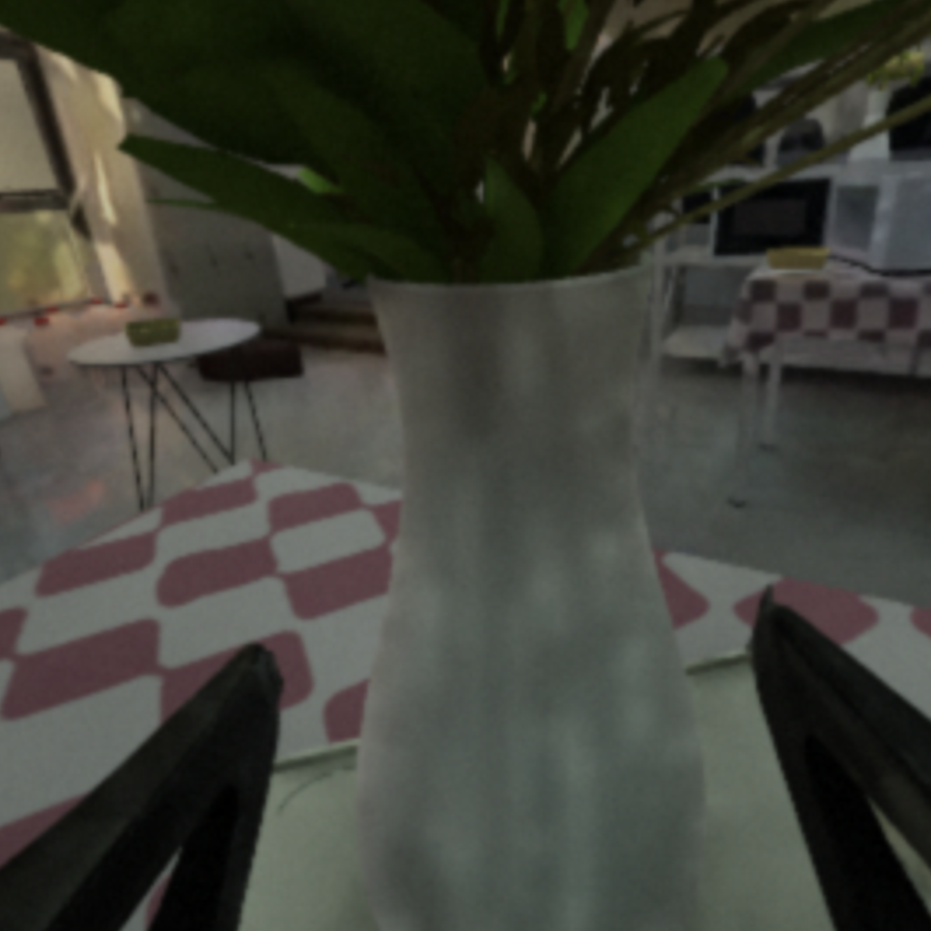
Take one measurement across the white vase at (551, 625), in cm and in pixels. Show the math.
Actual span ≈ 7.2 cm
Edges: (378, 639), (671, 617)
Span in pixels = √((671 − 378)² + (639 − 617)²) = 294 px
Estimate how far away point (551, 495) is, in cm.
11.8
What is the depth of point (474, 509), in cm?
12.0
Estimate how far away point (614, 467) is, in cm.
12.5
